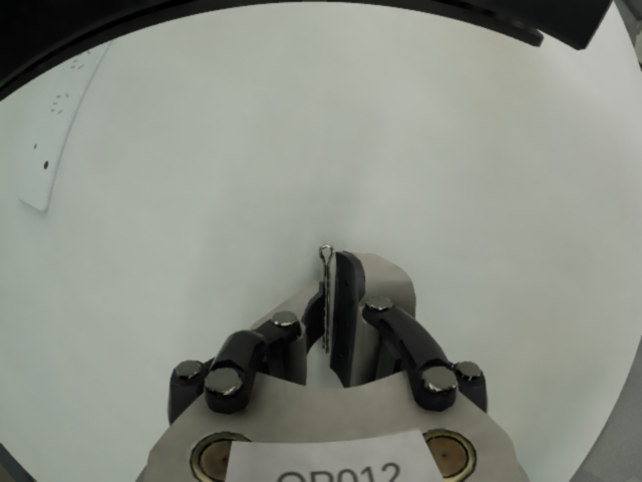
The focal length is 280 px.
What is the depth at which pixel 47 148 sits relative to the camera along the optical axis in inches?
5.50

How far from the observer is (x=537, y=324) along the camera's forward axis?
0.141 metres

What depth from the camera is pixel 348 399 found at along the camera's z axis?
52 mm

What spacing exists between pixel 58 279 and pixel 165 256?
0.111 meters

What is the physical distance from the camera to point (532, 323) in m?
0.141

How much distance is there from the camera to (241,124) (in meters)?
0.143

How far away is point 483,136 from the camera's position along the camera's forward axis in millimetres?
142

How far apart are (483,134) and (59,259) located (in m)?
0.304

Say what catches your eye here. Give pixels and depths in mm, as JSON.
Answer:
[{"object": "silver cotter pin", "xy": [322, 247], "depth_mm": 132}]

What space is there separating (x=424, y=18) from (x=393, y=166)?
0.393ft

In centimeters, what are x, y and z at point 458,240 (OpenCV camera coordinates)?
(7.6, 0.0, 14.2)

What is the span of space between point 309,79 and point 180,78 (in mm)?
85

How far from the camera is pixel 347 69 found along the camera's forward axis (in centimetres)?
14.2

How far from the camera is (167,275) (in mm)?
143

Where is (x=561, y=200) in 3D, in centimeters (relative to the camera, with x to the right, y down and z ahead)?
(16.6, -2.8, 14.1)
